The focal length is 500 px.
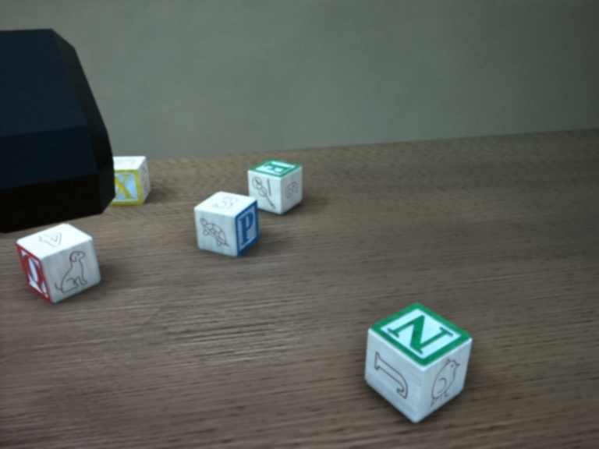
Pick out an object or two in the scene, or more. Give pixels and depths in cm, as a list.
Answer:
- white cube (62, 268): 26.8 cm

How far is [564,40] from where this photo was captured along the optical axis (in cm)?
52.5

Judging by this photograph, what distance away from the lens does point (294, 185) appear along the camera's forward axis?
0.374 m

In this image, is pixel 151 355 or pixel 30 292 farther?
pixel 30 292

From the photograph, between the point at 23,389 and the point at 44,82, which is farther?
the point at 23,389

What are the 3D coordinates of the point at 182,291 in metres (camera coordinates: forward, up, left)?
(0.282, -0.038, 0.066)

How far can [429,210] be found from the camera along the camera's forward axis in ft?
1.239

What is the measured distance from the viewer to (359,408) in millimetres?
205

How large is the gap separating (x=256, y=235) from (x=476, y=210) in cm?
17.0

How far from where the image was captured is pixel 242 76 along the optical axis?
0.470m

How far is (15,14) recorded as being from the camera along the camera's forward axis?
1.346ft

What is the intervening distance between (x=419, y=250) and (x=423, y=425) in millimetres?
143

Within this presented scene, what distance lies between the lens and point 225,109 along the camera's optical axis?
48.1 centimetres

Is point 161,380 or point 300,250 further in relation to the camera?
point 300,250

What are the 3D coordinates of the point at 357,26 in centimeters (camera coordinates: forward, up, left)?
(47.3, 18.9, -5.5)

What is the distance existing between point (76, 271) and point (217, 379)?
111mm

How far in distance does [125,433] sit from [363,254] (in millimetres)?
176

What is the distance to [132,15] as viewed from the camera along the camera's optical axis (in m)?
0.429
